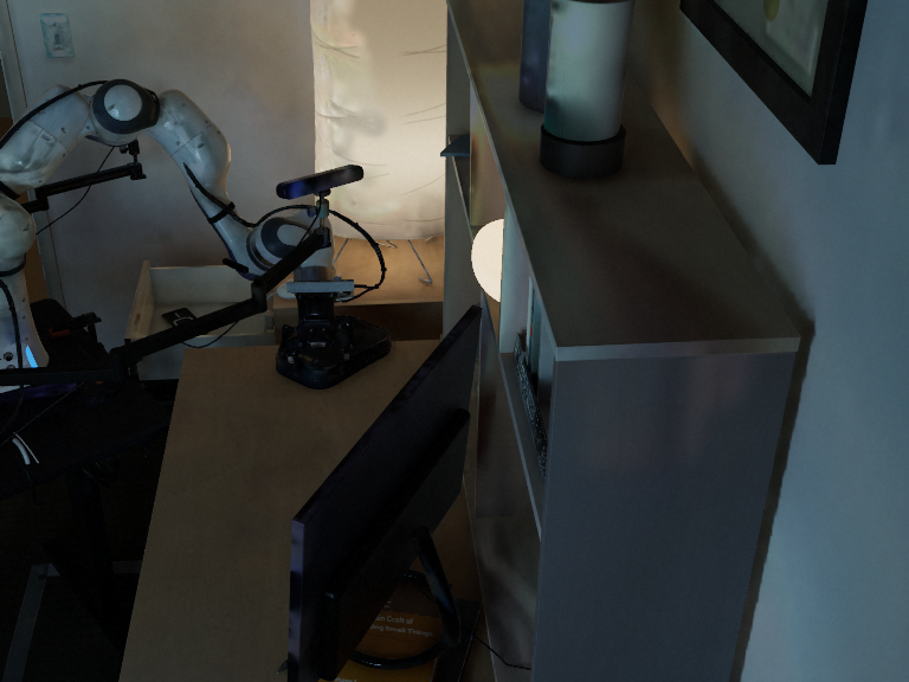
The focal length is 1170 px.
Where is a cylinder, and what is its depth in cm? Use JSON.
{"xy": [574, 46], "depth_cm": 137.0}
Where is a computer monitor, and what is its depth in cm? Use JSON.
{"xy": [371, 500], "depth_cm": 150.6}
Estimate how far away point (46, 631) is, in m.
2.843
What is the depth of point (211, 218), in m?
2.396
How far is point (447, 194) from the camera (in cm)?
233.4
